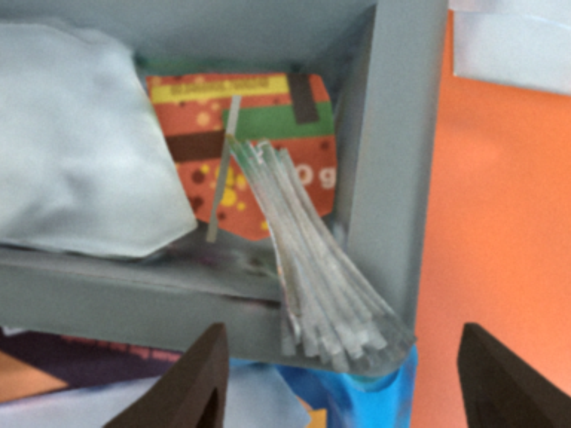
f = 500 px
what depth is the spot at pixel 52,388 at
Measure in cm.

19.9 centimetres.

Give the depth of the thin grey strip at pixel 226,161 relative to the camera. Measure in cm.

20.8 centimetres.

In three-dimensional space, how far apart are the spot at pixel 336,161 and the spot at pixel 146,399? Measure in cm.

13.4 centimetres.

